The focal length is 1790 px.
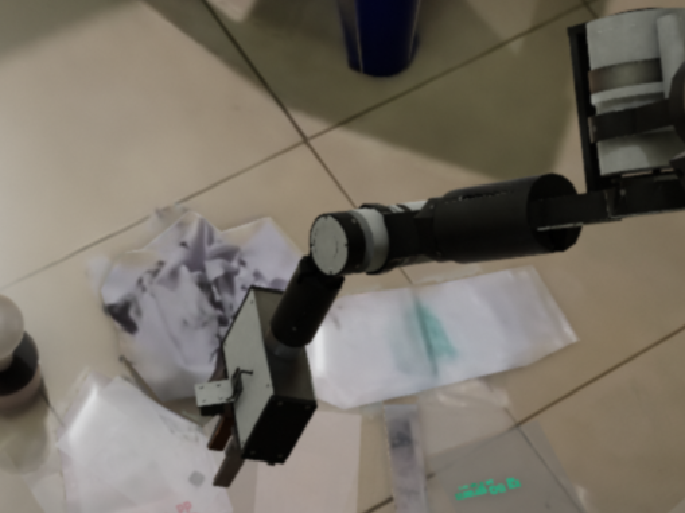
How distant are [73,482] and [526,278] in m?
0.554

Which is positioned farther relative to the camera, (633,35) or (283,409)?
(283,409)

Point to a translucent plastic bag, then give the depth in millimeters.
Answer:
(171, 478), 1828 millimeters

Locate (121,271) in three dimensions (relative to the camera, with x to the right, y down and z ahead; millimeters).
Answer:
(-237, 16, 1918)

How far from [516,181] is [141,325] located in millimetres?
598

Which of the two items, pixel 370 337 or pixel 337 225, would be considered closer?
pixel 337 225

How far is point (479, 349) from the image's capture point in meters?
1.942

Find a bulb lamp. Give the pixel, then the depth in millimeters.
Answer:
(11, 379), 1818 millimeters

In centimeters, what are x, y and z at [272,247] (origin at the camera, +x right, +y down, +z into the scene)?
(-7.6, -1.0, 195.3)

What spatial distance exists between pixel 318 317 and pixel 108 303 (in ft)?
1.353

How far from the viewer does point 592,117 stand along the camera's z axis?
1.301 meters

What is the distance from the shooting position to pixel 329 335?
1.931 meters

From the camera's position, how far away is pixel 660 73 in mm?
1272

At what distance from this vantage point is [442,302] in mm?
1967

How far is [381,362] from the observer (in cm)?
191.9

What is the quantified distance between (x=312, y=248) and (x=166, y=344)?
34.7 cm

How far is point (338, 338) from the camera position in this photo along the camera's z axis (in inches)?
75.96

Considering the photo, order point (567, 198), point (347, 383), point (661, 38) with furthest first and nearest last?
point (347, 383)
point (567, 198)
point (661, 38)

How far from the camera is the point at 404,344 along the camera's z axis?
193.4 cm
